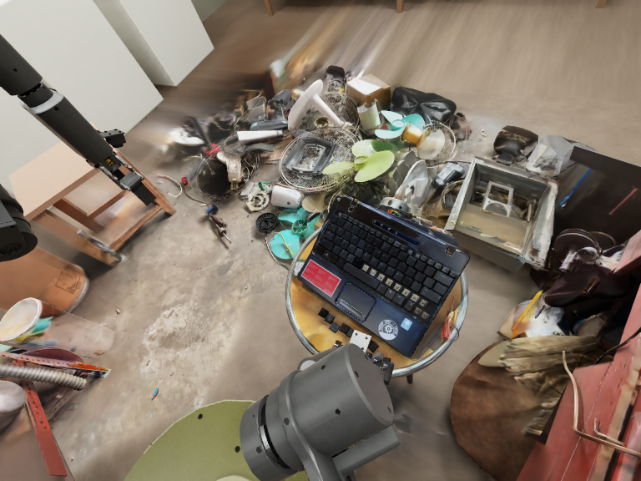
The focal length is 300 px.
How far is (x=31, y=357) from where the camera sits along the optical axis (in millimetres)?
1022

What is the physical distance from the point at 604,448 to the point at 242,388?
1.01 m

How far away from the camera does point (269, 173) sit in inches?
66.60

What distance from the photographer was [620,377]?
471mm

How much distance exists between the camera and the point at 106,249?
4.817 feet

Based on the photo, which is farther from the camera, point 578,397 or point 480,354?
point 480,354

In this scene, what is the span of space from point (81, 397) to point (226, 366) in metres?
0.64

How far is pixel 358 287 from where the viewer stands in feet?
1.96

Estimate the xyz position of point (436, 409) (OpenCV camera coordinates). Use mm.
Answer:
(368, 534, 951)

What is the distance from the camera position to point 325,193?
4.783 feet

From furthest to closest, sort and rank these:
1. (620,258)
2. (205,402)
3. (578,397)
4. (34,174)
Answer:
(34,174) → (205,402) → (620,258) → (578,397)

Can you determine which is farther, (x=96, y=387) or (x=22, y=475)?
(x=96, y=387)

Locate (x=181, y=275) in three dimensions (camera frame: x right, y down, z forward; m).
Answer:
(-0.670, 0.171, 1.451)

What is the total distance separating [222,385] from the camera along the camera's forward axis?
3.731ft

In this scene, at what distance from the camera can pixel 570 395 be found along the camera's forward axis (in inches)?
22.30

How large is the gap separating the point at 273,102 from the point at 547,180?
59.10 inches

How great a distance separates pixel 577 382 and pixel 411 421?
1.722ft
